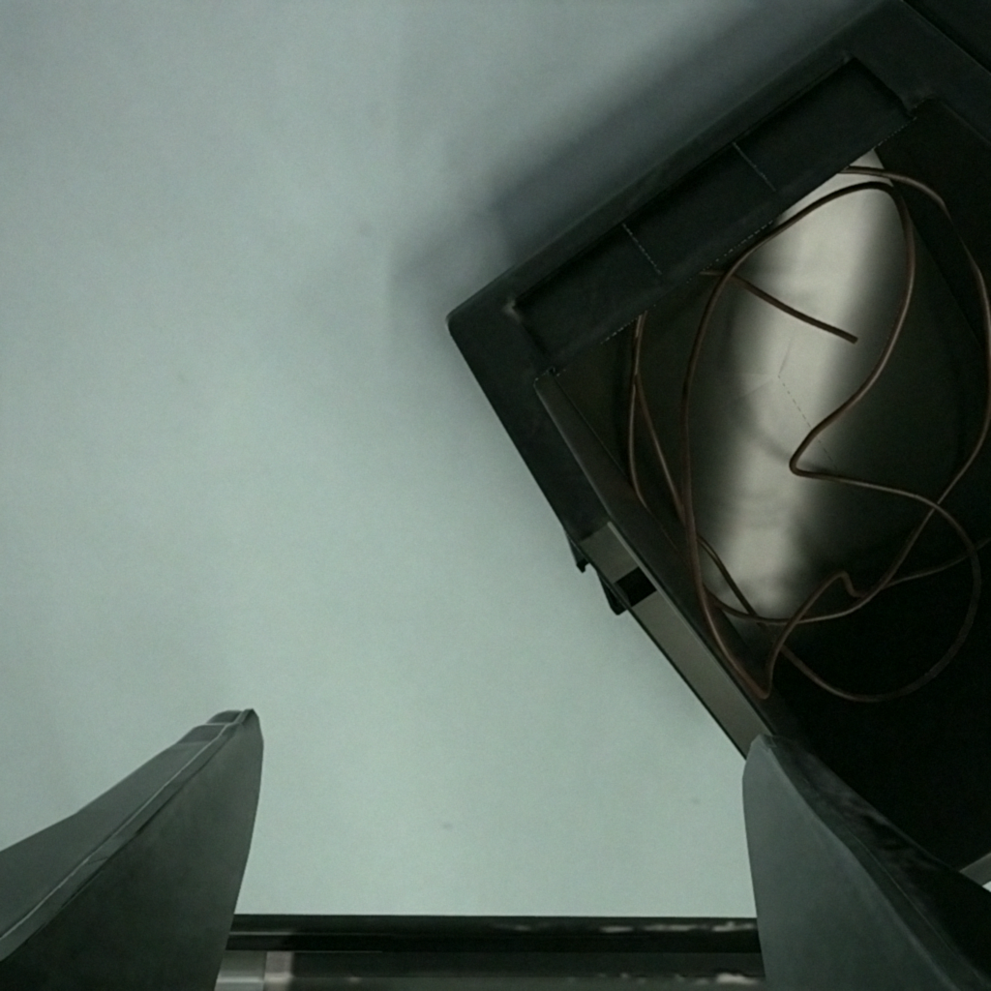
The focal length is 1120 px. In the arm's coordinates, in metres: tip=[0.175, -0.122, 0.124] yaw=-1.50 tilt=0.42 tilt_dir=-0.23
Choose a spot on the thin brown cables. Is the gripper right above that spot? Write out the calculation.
Thin brown cables: at (637, 334)
Spot straight below the gripper: (437, 345)
Offset right in the image ≈ 0.051 m
Offset up in the image ≈ 0.005 m
Image right, in the arm's axes = (cos(yaw), sin(yaw)) = (cos(-1.50), sin(-1.50)) = (0.071, -0.997)
Image up, in the arm's axes = (-sin(yaw), cos(yaw)) = (0.997, 0.071)
Move = offset right × image right + offset up × image up = 0.051 × (0.071, -0.997) + 0.005 × (0.997, 0.071) = (0.009, -0.050) m
Goal = tip + move = (0.175, -0.122) + (0.009, -0.050) = (0.184, -0.172) m
Distance to move = √(0.009² + (-0.050)²) = 0.051 m
Lined up (within 0.02 m)? 0.051 ≥ 0.02, so no
